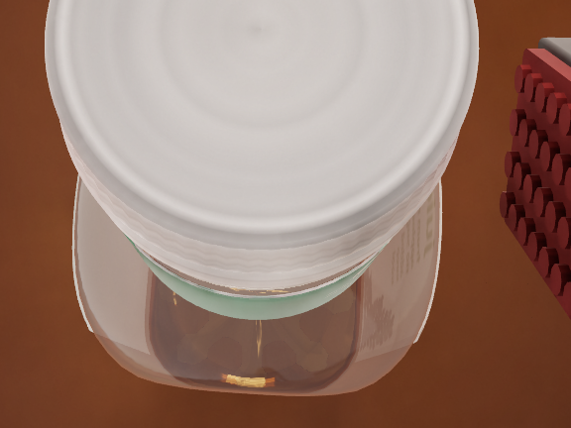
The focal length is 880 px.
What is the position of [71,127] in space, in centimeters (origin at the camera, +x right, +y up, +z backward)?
(-1.8, 0.7, -7.5)

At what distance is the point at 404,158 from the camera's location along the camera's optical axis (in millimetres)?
76

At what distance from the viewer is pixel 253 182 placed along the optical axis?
7.5cm

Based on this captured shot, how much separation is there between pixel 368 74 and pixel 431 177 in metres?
0.011

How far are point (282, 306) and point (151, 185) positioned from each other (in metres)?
0.042

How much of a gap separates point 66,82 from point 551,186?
5.0cm

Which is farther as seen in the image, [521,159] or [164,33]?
[521,159]

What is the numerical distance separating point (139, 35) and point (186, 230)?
1.8 cm

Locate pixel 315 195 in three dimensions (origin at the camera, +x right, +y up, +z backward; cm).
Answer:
(0.3, 0.2, -7.5)

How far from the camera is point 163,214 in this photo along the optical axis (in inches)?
2.91

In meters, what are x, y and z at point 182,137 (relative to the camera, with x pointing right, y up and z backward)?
(-0.009, 0.007, -0.075)

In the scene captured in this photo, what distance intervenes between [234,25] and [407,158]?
0.063 ft

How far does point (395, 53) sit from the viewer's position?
0.077m

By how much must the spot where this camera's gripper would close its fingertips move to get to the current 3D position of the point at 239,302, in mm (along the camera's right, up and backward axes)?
(0, -22, 0)

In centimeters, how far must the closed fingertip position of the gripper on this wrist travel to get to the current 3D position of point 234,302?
2.2

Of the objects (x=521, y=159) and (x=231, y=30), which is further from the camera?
(x=521, y=159)

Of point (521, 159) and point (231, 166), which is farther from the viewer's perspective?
point (521, 159)

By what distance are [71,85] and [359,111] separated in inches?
0.98

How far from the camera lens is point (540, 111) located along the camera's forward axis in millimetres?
93

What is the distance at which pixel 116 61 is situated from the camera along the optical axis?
76 mm

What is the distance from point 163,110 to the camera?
0.248 ft

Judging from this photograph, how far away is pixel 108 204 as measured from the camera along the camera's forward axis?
8.3 cm

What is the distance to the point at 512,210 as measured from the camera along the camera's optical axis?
0.103 m
